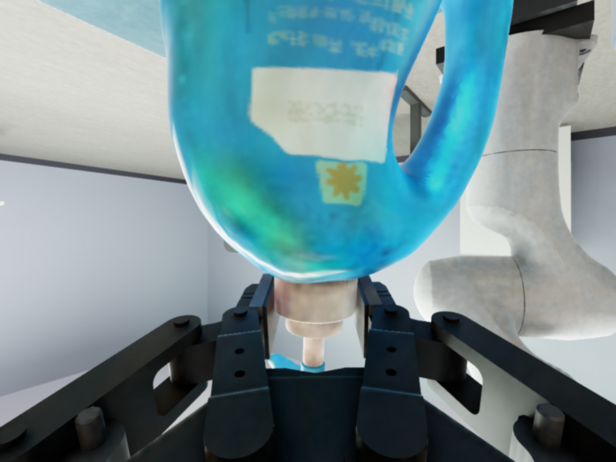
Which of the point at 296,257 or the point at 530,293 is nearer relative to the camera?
the point at 296,257

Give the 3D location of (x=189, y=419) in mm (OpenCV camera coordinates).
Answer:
(-25, 40, 71)

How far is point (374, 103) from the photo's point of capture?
10.8 cm

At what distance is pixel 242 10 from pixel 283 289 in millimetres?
95

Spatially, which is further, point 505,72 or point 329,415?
point 505,72

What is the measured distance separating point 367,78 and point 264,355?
0.104 meters

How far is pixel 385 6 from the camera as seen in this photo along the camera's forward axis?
0.101 meters

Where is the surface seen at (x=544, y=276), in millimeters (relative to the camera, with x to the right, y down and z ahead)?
(296, 57, 414)

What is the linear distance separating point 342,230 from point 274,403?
0.187 feet

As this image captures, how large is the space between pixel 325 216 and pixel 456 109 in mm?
79

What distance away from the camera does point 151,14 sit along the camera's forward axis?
0.392 metres

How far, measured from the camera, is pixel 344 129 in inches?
4.18

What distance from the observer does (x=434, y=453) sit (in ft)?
0.201

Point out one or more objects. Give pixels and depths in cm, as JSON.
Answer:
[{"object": "blue detergent bottle", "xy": [252, 167], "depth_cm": 10.2}]

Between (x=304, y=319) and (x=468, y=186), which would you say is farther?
(x=468, y=186)

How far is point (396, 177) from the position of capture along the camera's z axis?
0.117 m

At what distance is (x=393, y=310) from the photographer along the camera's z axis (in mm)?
110

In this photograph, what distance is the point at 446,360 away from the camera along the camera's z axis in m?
0.104
